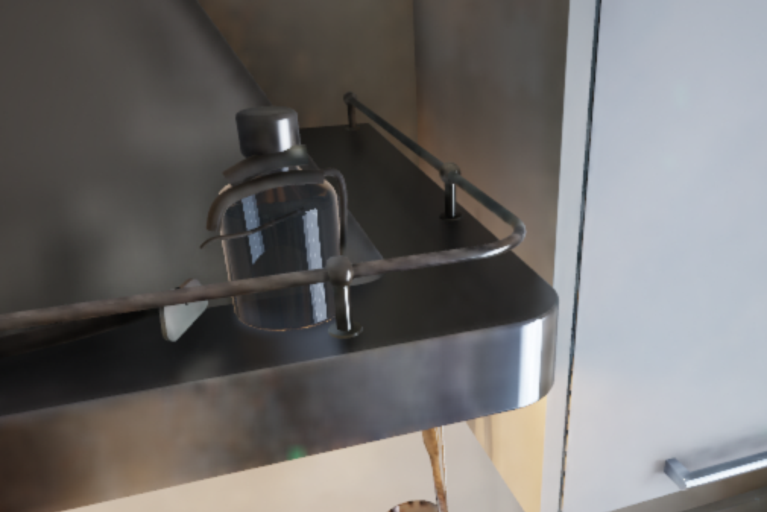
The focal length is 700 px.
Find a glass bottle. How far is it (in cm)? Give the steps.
Pixel: (269, 211)
Endpoints: (219, 193), (346, 193)
Size in pixels = 346 - 219 = 127 px
True size ≈ 5.5 cm
Depth = focal length × true size / size in pixels = 700 × 5.5 / 127 = 30.3 cm
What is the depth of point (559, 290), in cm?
52.1
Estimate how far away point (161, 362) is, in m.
0.298
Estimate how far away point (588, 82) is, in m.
0.456
